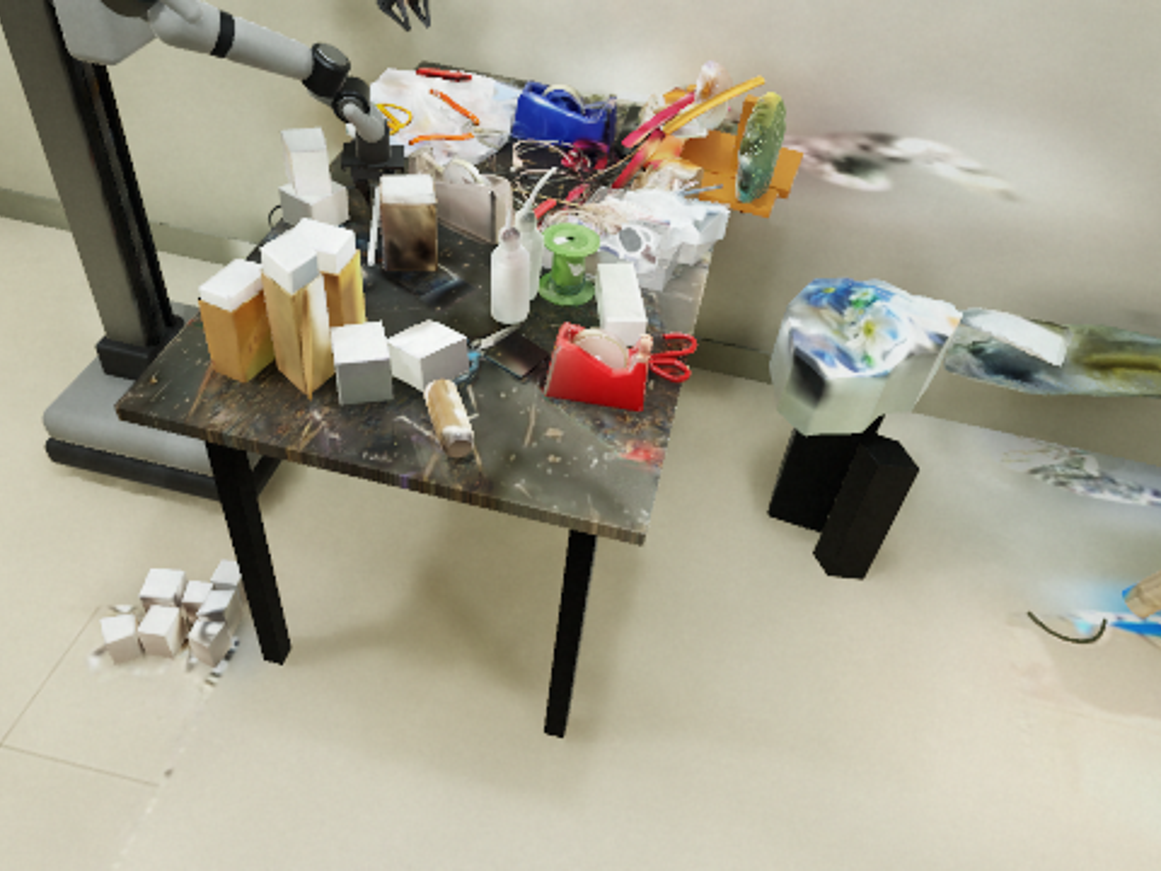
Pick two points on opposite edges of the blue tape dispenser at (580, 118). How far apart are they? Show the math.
Actual size ≈ 20.4 cm
Edges: (517, 106), (616, 125)
Size in the image = √((616 - 517)² + (125 - 106)²) = 101 px
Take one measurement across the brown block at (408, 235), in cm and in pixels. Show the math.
Actual size ≈ 15.3 cm
Edges: (408, 177), (408, 270)
Size in the image = 270 - 177 = 93 px
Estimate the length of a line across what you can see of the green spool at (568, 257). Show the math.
Actual size ≈ 13.4 cm
Edges: (565, 304), (572, 222)
Size in the image = √((572 - 565)² + (304 - 222)²) = 82 px
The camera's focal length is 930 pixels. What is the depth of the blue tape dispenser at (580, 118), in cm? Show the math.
Distance from the camera = focal length × actual size / size in the image = 930 × 20.4 / 101 = 187.8 cm
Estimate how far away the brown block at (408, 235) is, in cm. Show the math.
Distance from the camera = focal length × actual size / size in the image = 930 × 15.3 / 93 = 153.0 cm
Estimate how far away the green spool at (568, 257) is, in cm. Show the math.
Distance from the camera = focal length × actual size / size in the image = 930 × 13.4 / 82 = 152.0 cm
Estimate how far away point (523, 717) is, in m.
1.788
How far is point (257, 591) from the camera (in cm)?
165.3
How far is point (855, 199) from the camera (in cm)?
216.7
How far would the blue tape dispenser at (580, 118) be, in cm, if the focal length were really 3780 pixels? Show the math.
Distance from the camera = focal length × actual size / size in the image = 3780 × 20.4 / 101 = 763.5 cm
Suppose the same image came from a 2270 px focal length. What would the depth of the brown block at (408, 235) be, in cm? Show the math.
Distance from the camera = focal length × actual size / size in the image = 2270 × 15.3 / 93 = 373.5 cm
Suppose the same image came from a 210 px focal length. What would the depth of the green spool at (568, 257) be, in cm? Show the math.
Distance from the camera = focal length × actual size / size in the image = 210 × 13.4 / 82 = 34.3 cm
